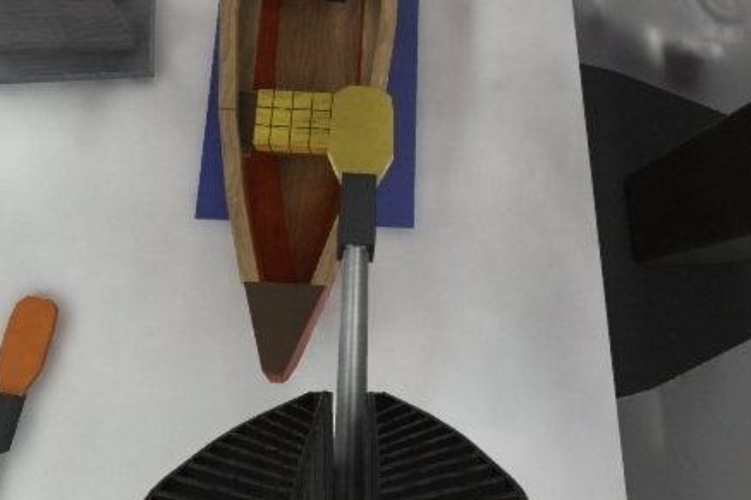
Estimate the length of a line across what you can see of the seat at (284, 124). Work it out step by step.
Real size ≈ 3.2 cm
Edges: (283, 151), (287, 91)
Size in pixels = √((287 - 283)² + (151 - 91)²) = 60 px
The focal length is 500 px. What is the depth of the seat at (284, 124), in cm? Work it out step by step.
Depth = focal length × real size / size in pixels = 500 × 3.2 / 60 = 26.7 cm
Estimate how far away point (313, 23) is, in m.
0.32
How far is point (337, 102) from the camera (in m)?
0.20
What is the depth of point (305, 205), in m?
0.29
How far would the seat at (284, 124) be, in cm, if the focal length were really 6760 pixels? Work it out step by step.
Depth = focal length × real size / size in pixels = 6760 × 3.2 / 60 = 360.5 cm
